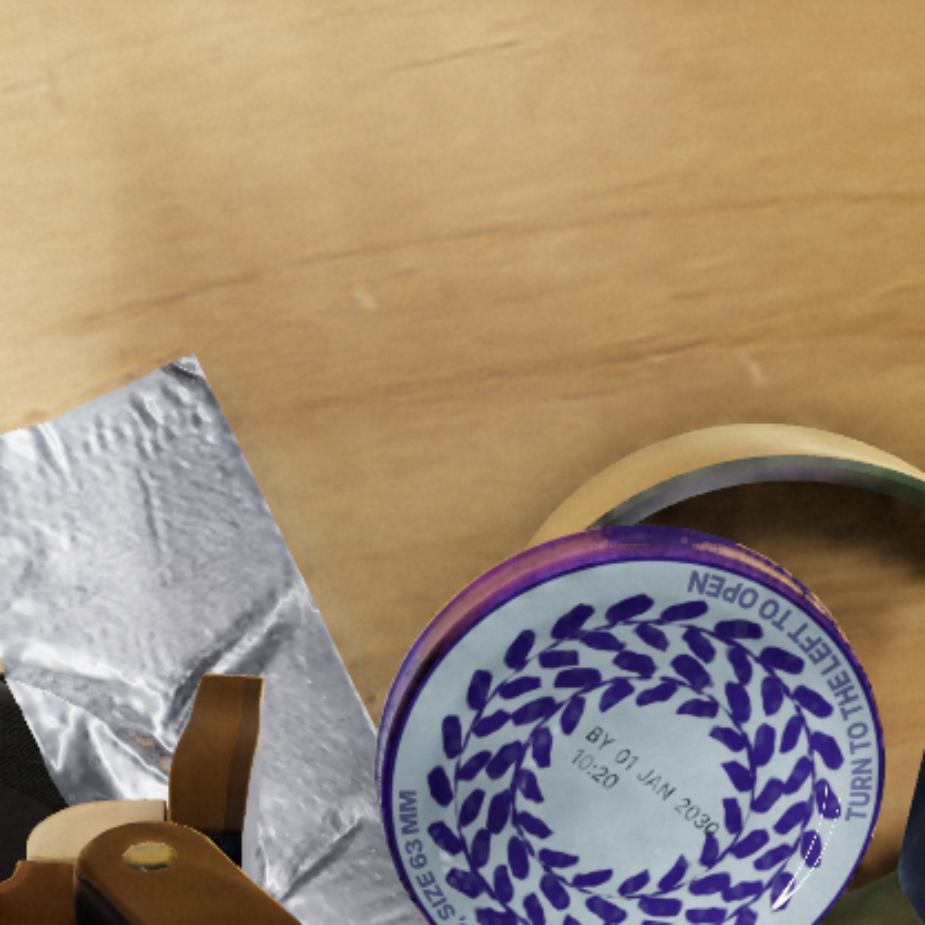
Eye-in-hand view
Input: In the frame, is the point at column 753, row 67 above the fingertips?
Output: Yes.
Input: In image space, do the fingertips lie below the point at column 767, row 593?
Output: Yes.
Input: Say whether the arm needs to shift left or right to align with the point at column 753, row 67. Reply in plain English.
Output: I'm going with right.
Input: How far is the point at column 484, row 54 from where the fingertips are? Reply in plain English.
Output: 91 millimeters away.
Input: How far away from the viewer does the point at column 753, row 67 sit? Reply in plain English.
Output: Approximately 184 millimeters.
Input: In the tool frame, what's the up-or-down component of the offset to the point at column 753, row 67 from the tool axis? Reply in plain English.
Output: Around 77 millimeters up, I think.
